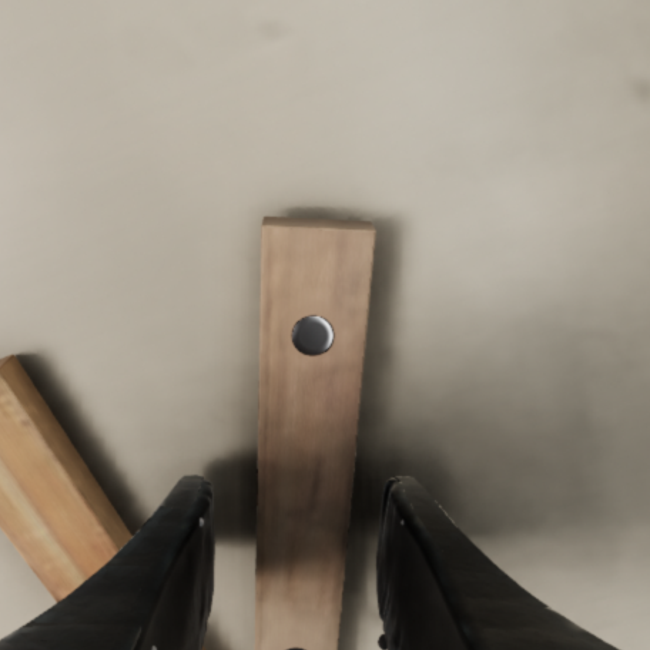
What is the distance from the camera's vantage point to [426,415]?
0.408 feet

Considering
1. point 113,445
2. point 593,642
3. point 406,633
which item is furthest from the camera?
point 113,445

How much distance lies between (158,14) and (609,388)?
0.099m

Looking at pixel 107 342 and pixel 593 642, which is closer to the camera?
pixel 593 642

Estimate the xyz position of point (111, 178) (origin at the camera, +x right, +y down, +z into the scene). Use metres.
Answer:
(-0.034, -0.023, 0.108)

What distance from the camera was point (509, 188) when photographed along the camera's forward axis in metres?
0.111

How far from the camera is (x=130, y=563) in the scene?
0.290 ft

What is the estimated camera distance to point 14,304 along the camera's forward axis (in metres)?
0.114

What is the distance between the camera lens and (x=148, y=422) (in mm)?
122

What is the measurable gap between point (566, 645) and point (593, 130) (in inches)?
3.06

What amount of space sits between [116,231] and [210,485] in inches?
1.83

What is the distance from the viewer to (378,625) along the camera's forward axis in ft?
0.465

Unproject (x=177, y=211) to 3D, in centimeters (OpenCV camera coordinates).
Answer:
(-2.4, -1.8, 11.0)

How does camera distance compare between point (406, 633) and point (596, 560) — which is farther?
point (596, 560)

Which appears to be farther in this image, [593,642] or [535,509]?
[535,509]

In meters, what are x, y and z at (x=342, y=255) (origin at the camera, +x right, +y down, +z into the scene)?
(0.003, -0.010, 0.106)

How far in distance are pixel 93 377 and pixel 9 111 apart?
0.044m

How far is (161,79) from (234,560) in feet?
0.300

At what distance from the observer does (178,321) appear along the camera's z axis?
0.116 metres

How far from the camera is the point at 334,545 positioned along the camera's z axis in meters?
0.125

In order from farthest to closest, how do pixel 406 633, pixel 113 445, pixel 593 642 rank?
1. pixel 113 445
2. pixel 406 633
3. pixel 593 642

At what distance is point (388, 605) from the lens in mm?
113

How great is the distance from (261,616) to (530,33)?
11.5 cm
